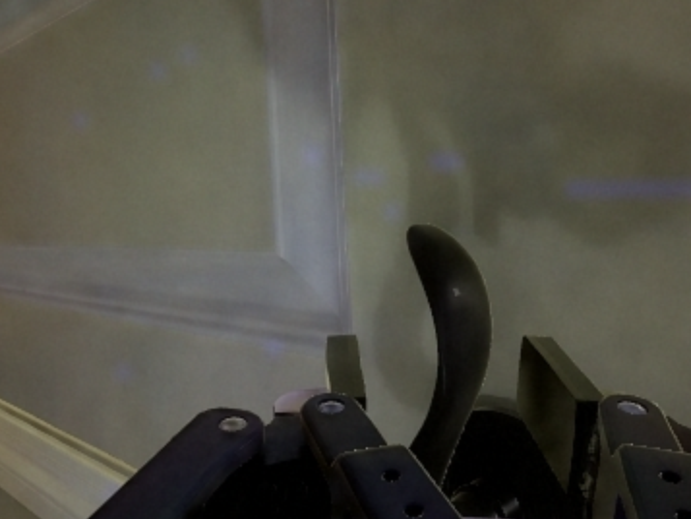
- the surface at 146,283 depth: 41.1 centimetres
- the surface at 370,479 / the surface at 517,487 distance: 14.7 centimetres
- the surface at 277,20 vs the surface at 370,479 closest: The surface at 370,479
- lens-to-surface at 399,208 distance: 25.4 centimetres
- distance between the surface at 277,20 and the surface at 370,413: 18.3 centimetres
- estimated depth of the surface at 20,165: 51.2 centimetres
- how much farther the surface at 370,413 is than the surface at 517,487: 5.4 centimetres
